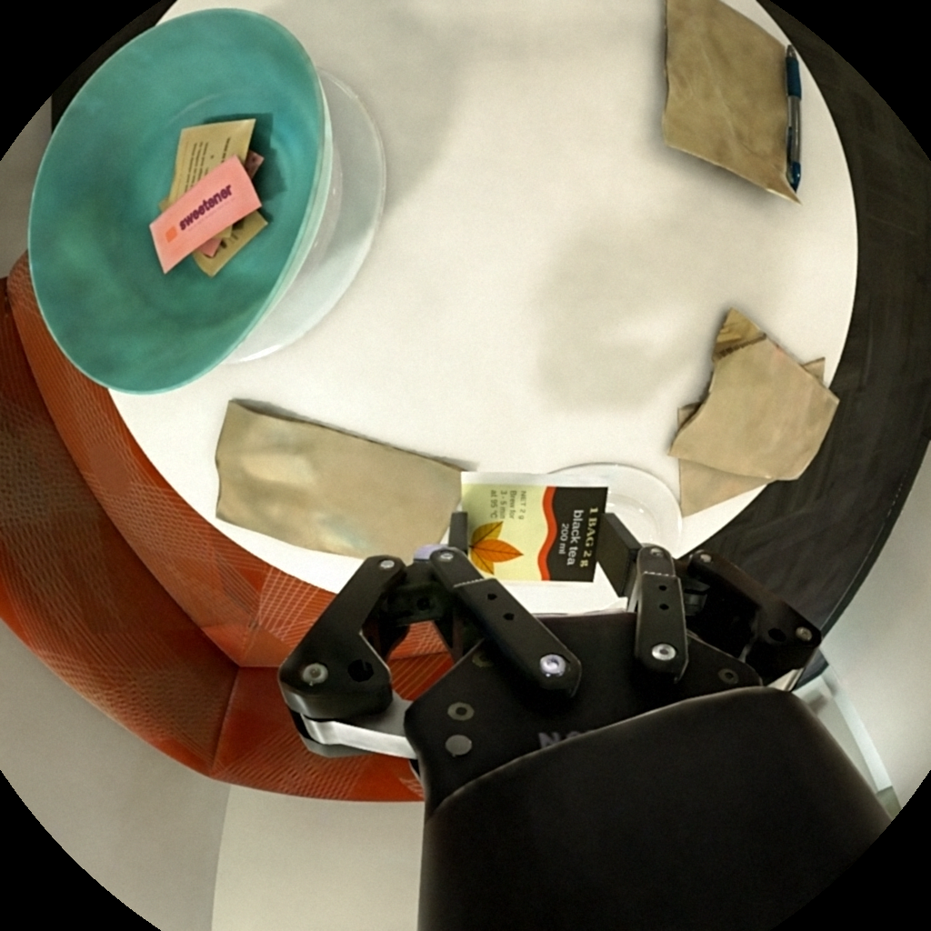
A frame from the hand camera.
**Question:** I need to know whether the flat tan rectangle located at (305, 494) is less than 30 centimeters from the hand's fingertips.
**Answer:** Yes.

